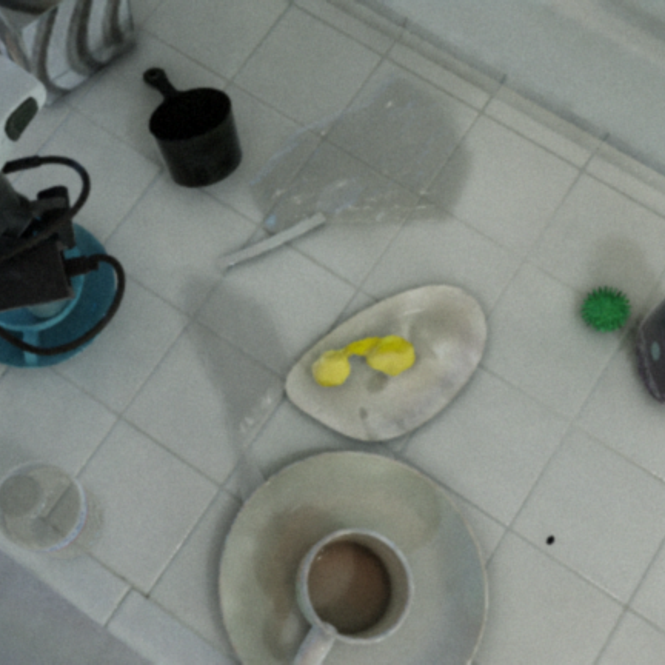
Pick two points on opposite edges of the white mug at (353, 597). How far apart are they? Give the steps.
Actual size ≈ 8.3 cm
Endpoints: (352, 643), (356, 528)
Apparent size = sqrt((356 - 352)^2 + (643 - 528)^2) = 115 px
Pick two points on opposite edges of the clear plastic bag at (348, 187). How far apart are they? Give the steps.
Actual size ≈ 20.8 cm
Endpoints: (273, 236), (450, 124)
Apparent size = sqrt((450 - 273)^2 + (236 - 124)^2) = 209 px
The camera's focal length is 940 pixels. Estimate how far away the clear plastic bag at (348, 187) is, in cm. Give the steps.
Depth = focal length * actual size / apparent size = 940 * 20.8 / 209 = 93.6 cm
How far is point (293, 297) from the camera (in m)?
0.873
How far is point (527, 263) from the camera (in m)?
0.878
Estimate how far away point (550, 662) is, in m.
0.779
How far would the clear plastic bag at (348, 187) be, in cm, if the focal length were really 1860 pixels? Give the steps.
Depth = focal length * actual size / apparent size = 1860 * 20.8 / 209 = 185.1 cm
